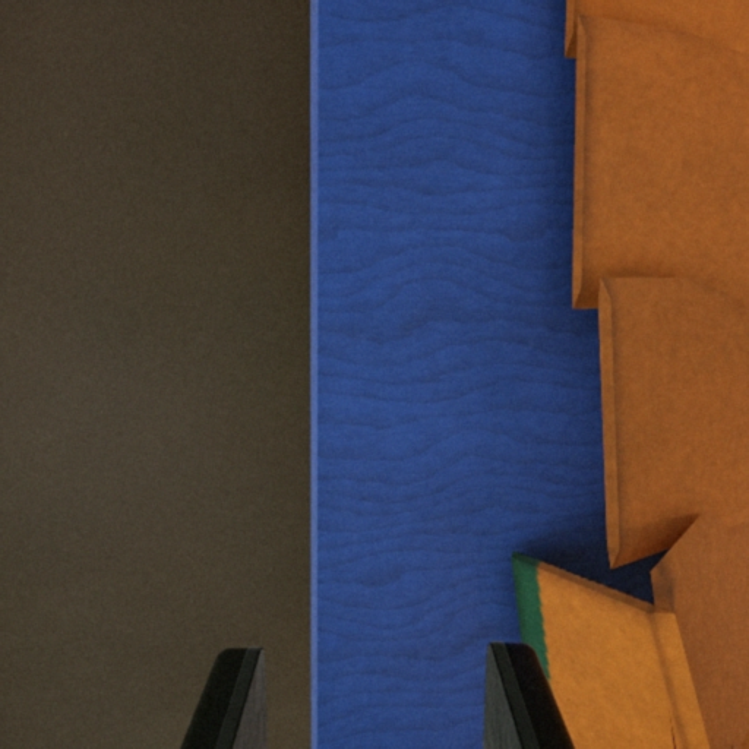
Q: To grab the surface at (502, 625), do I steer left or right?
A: right
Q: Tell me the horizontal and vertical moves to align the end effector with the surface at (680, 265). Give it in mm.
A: right 90 mm, up 61 mm
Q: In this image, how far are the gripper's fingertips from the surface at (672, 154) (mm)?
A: approx. 165 mm
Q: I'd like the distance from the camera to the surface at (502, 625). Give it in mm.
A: approx. 209 mm
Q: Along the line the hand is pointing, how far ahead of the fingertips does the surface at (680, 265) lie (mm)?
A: approx. 106 mm
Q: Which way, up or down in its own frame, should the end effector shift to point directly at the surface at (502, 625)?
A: down
